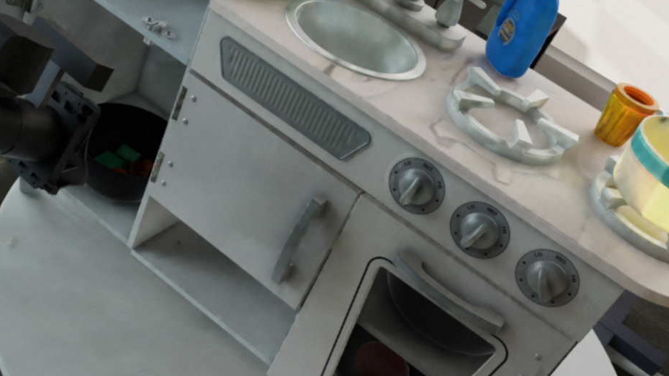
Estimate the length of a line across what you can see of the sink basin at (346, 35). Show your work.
Actual size ~ 16.6 cm
Opposite edges: (287, 4), (424, 72)
Size in the image = sqrt((424 - 287)**2 + (72 - 4)**2) = 153 px
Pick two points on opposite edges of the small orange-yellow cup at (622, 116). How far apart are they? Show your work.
Actual size ~ 6.9 cm
Opposite edges: (603, 142), (642, 90)
Size in the image = sqrt((642 - 603)**2 + (142 - 90)**2) = 65 px
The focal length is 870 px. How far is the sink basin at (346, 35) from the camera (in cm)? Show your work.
Distance = focal length * actual size / size in the image = 870 * 16.6 / 153 = 94.4 cm
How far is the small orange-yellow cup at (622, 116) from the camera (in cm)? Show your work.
Distance = focal length * actual size / size in the image = 870 * 6.9 / 65 = 92.4 cm
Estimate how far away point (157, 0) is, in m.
1.055
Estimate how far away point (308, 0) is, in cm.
98.0
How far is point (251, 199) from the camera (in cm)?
98.6
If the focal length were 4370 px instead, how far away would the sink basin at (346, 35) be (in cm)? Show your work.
Distance = focal length * actual size / size in the image = 4370 * 16.6 / 153 = 474.1 cm
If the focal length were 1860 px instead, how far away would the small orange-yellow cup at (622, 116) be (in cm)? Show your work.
Distance = focal length * actual size / size in the image = 1860 * 6.9 / 65 = 197.4 cm
